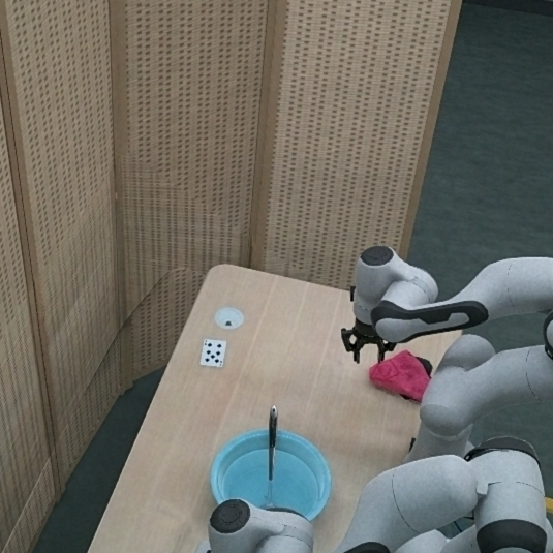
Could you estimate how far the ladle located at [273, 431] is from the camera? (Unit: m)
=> Approximately 2.40 m.
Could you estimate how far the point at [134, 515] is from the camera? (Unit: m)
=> Approximately 2.34 m.
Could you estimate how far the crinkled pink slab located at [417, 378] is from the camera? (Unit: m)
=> Approximately 2.64 m.
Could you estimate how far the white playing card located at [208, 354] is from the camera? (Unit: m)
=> Approximately 2.68 m.
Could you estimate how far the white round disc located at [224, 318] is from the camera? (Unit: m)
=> Approximately 2.77 m.
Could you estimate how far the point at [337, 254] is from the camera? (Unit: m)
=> Approximately 3.46 m.
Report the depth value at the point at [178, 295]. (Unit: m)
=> Roughly 3.35 m.
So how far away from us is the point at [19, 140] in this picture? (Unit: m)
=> Around 2.24 m.
